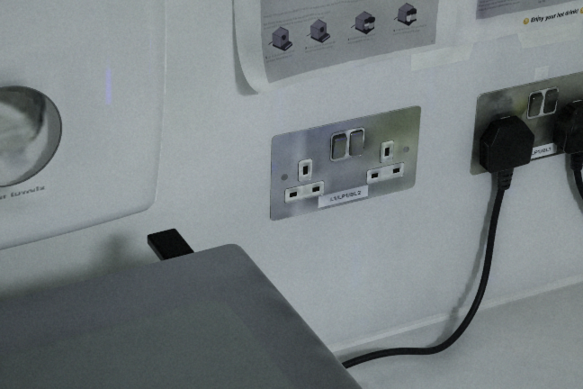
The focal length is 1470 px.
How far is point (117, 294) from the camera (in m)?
1.04
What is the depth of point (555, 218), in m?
1.46
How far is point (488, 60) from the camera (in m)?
1.32
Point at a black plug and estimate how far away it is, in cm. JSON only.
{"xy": [507, 148], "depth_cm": 135.3}
